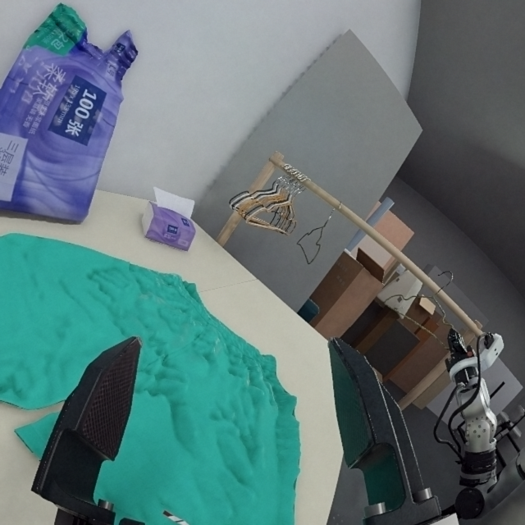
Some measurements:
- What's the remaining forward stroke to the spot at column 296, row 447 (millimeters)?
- 39 mm from the fingertips.
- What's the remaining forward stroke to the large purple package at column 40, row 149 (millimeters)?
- 249 mm from the fingertips.
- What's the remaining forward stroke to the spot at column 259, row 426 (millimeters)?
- 65 mm from the fingertips.
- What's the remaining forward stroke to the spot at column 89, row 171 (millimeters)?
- 323 mm from the fingertips.
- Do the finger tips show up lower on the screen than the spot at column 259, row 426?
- No.
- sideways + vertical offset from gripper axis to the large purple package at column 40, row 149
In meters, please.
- Shift 0.324 m left and 0.089 m up.
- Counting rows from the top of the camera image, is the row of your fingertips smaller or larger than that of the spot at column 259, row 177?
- The row number is larger for the fingertips.
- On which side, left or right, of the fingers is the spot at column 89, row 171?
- It's left for the spot at column 89, row 171.
